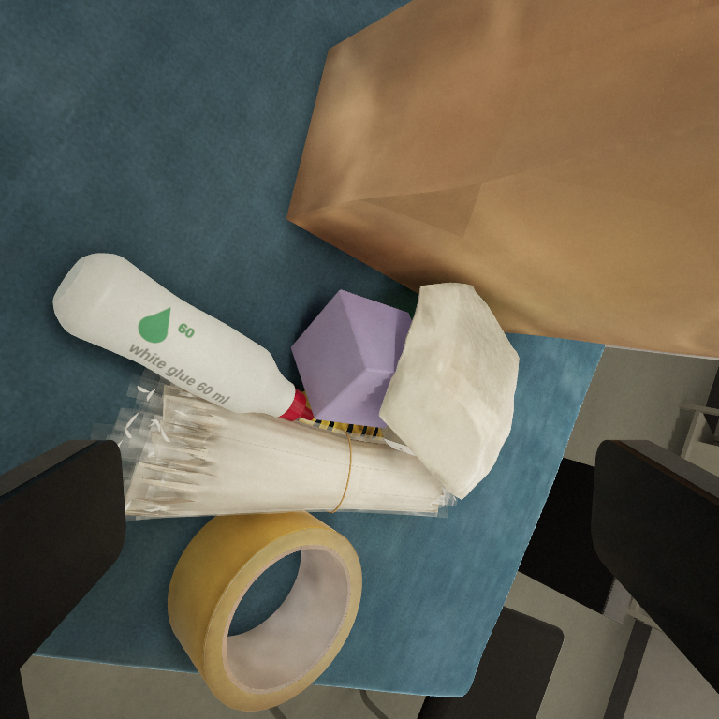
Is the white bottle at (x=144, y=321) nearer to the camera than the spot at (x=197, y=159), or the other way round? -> the white bottle at (x=144, y=321)
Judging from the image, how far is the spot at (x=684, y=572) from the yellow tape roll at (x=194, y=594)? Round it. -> 24 cm
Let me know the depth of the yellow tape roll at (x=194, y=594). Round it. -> 25 cm
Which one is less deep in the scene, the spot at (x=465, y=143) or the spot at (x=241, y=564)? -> the spot at (x=465, y=143)
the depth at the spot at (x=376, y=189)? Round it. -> 22 cm
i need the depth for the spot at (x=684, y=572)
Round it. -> 6 cm
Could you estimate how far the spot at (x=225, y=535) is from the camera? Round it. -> 26 cm
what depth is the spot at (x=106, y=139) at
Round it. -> 22 cm
